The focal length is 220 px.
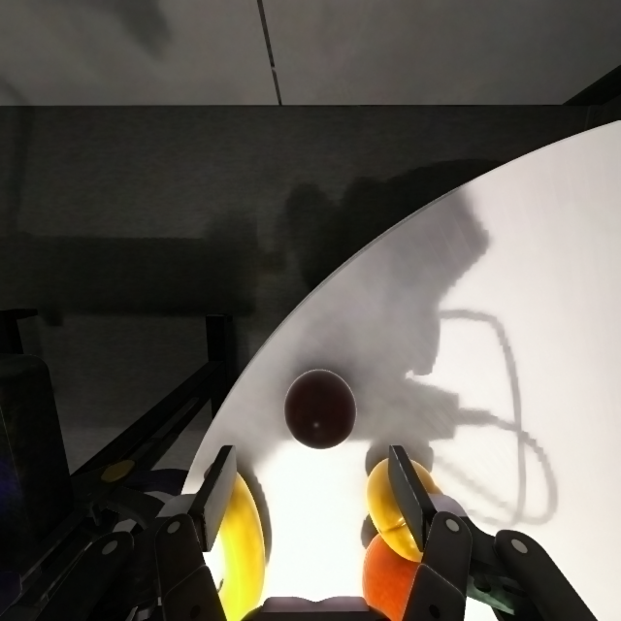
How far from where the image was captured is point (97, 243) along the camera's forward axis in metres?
0.91

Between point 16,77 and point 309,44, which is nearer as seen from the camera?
point 309,44

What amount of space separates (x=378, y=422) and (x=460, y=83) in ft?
3.41

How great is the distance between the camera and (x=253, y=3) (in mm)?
498

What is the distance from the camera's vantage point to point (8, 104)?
2.653ft

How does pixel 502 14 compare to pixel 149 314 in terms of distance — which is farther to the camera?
pixel 149 314

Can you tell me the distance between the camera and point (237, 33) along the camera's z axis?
0.56 metres

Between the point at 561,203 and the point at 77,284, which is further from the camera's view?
the point at 77,284

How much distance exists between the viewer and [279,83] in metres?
0.71

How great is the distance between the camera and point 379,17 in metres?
0.52

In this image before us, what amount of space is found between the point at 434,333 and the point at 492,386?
7.0 cm

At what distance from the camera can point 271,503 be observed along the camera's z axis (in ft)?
0.70

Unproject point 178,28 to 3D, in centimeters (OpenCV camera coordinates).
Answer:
(-32.5, -69.2, 55.1)

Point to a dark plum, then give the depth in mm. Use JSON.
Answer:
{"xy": [325, 398], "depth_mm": 145}

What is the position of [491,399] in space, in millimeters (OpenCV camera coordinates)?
(154, 76, 191)

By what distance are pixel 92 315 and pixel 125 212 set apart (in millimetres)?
464

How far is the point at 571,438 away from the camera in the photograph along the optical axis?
196 mm

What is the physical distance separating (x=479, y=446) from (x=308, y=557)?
0.649 feet
